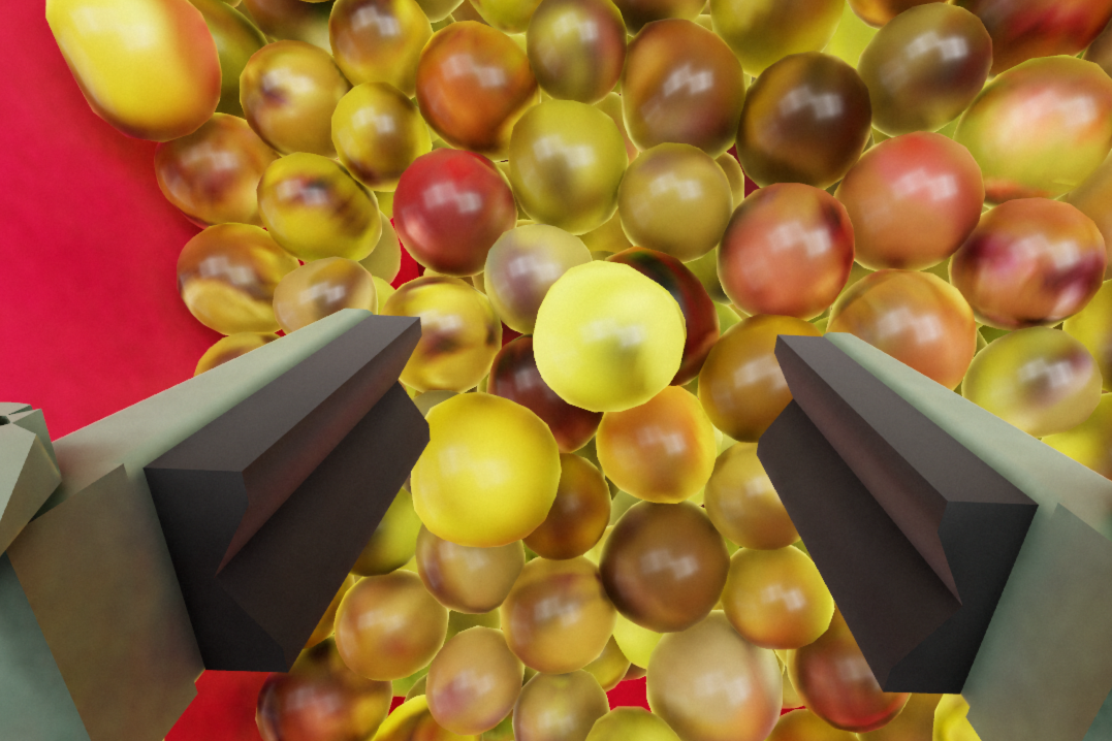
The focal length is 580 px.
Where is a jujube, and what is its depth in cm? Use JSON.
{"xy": [608, 314], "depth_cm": 11.9}
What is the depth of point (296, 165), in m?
0.160
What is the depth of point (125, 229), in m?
0.161
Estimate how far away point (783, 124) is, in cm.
14.9
